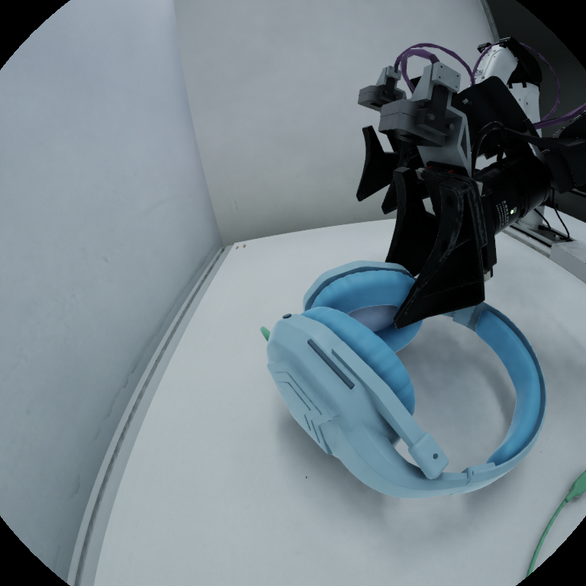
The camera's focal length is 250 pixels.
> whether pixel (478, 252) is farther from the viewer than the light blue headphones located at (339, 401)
Yep.
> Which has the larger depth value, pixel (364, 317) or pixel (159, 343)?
pixel (159, 343)
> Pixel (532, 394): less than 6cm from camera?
Nope.
